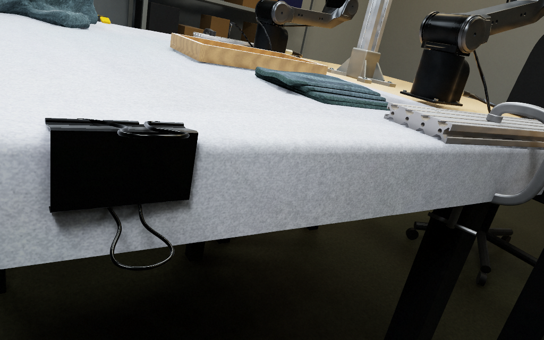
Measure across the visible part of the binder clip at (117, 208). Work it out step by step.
Physical size ~ 6.7 cm
Opposite edges: (116, 266), (121, 120)
Size in the image = sqrt((121 - 116)**2 + (266 - 120)**2) = 146 px
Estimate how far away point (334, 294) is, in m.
1.33
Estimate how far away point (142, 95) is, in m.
0.29
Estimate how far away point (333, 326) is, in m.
1.18
